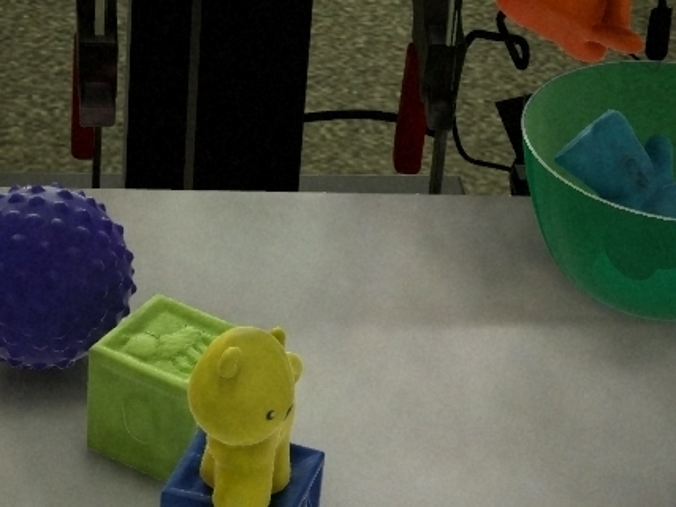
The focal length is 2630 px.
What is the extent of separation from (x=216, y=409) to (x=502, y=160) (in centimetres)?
163.5

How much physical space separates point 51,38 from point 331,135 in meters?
0.335

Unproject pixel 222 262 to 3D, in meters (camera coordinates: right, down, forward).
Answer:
(-0.057, 0.004, 1.297)

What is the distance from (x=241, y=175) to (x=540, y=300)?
0.266 m

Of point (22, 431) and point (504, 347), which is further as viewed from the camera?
point (504, 347)

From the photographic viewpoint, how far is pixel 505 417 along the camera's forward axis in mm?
1209

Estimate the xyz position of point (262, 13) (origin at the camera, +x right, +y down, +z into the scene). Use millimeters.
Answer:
(-42, -131, 1440)

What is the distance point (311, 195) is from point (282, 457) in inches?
12.14

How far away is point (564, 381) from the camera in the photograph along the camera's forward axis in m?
1.236

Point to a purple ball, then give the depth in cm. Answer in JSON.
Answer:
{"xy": [49, 276], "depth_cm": 115.8}

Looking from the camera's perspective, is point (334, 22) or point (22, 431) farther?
point (334, 22)

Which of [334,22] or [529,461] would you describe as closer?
[529,461]

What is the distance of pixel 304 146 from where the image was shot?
2.615m

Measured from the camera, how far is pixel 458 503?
1.154 m

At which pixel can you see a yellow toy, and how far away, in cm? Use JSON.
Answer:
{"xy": [250, 438], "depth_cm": 101.6}

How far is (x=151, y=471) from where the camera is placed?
1149 mm

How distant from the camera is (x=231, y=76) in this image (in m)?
1.460

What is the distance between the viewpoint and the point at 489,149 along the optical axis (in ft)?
8.654

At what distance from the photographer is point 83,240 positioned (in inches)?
46.02
